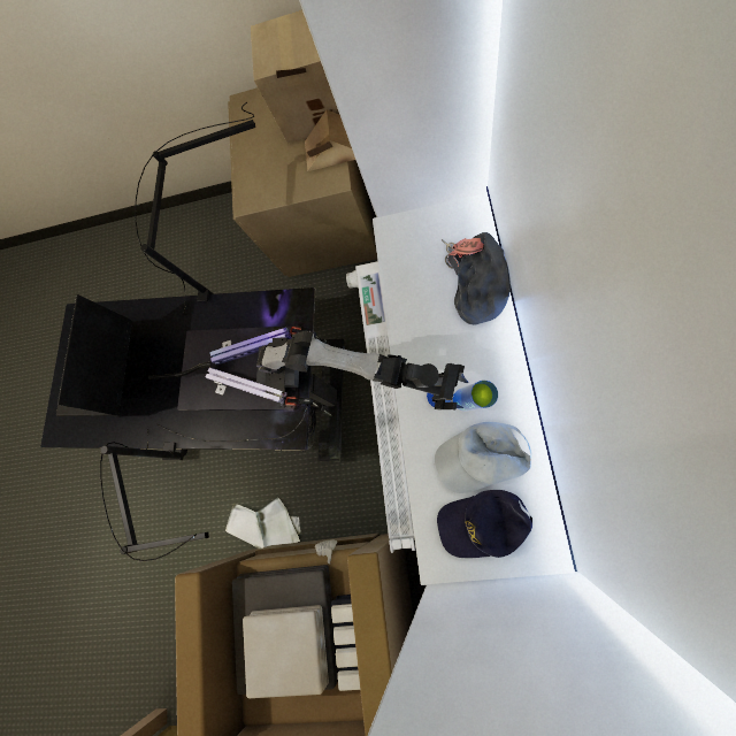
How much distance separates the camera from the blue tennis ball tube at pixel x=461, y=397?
about 1.3 meters
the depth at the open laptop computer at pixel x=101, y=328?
about 1.6 meters
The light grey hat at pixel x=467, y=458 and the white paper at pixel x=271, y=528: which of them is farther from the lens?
the white paper
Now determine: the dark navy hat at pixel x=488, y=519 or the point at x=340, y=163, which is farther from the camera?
the point at x=340, y=163
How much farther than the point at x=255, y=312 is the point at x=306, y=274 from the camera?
about 0.8 meters
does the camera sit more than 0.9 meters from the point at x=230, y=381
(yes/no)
yes
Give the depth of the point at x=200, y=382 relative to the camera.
about 1.7 meters
